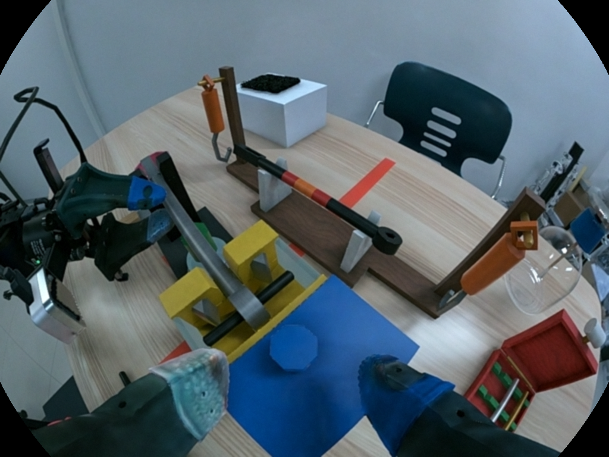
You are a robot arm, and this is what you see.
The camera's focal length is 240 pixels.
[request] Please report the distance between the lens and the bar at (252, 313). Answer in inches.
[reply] 4.4
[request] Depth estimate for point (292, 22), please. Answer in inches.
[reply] 23.7
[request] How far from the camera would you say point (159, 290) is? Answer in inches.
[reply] 8.5
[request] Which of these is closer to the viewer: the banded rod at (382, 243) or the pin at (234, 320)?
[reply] pin
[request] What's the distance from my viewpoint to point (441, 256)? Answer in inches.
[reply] 9.6
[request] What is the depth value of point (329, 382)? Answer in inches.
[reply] 3.2
